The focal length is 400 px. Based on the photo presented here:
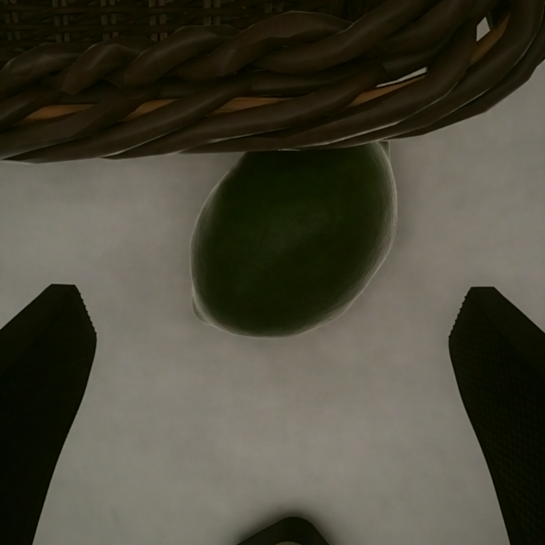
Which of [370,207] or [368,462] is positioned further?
[368,462]

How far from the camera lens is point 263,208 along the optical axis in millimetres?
95

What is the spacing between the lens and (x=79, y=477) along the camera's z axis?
0.670 ft

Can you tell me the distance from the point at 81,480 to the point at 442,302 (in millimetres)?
194

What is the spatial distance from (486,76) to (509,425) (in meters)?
0.065

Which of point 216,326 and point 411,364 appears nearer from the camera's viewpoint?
point 216,326

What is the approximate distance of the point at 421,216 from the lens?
15.1cm

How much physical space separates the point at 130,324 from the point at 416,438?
0.439 feet

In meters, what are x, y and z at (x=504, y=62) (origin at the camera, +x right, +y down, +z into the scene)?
(0.028, -0.025, 0.049)

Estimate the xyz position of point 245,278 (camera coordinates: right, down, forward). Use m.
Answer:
(-0.007, 0.002, 0.101)

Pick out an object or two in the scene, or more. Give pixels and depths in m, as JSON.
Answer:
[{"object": "green lime", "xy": [318, 233], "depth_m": 0.094}]

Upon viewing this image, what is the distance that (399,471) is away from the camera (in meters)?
0.172

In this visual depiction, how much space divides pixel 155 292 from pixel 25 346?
10.3 centimetres

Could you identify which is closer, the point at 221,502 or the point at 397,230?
the point at 397,230

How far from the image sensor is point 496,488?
0.084m

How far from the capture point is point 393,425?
0.168 metres

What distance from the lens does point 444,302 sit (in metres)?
0.155

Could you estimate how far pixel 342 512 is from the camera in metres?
0.180
